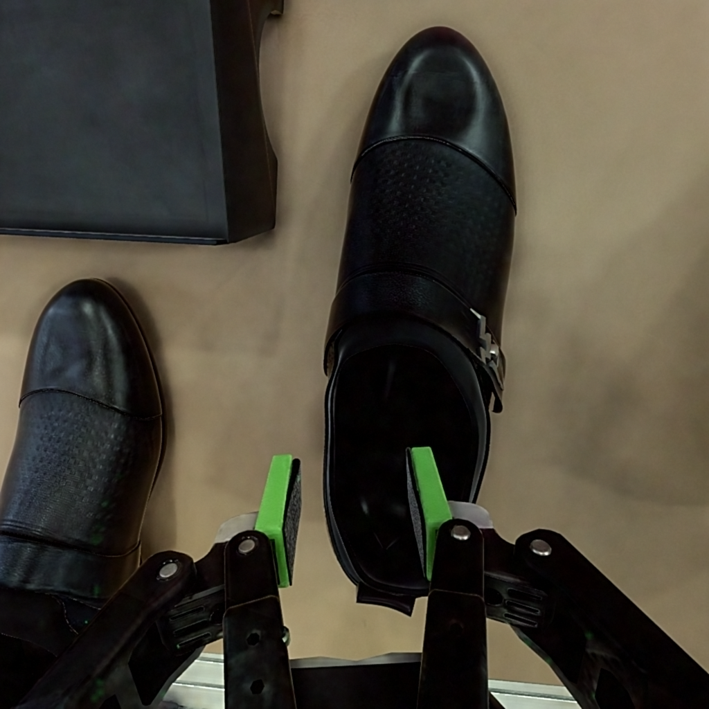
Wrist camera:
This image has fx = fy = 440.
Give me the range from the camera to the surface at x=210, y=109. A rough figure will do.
about 19 cm
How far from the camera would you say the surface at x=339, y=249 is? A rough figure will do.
about 26 cm
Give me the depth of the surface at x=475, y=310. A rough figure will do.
about 19 cm
